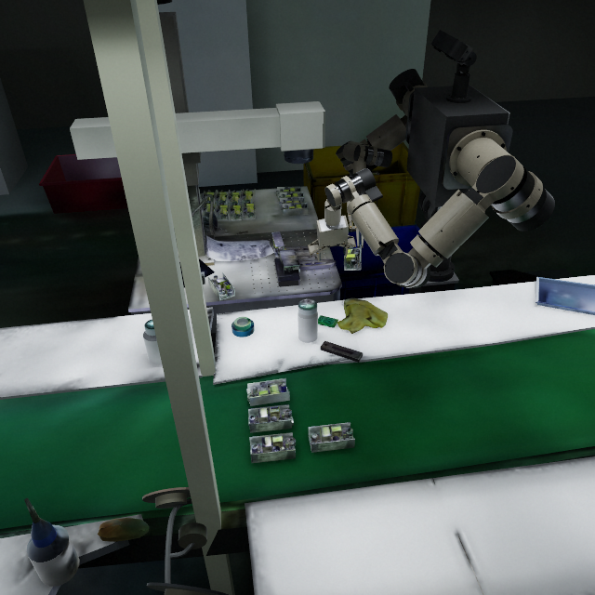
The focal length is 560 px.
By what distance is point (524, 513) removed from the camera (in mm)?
1125

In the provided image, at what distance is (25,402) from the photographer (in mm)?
1412

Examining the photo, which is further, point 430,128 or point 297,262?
point 297,262

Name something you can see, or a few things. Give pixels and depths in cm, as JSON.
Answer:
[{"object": "cylindrical container", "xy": [305, 323], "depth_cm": 152.5}, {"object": "yellow cloth", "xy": [357, 319], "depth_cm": 163.9}, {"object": "blue-grey tray", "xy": [565, 290], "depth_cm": 174.8}]

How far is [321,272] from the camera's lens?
182.2cm

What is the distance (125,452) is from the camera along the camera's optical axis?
4.192ft

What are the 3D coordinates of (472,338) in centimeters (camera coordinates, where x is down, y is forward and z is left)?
(11.7, 157.2, -49.4)

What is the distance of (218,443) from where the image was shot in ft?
4.242

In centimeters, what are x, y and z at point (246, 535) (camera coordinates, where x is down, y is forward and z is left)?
(48.5, 113.4, 10.3)

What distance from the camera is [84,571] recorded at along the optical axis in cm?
181.1

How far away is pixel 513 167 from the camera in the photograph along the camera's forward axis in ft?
4.087

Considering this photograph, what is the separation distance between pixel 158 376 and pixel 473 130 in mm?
1052

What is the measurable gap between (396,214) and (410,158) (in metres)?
0.982

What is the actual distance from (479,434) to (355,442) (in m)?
0.291

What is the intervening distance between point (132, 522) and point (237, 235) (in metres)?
1.154

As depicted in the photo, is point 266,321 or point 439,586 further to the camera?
point 266,321

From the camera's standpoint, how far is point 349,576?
1.026 meters
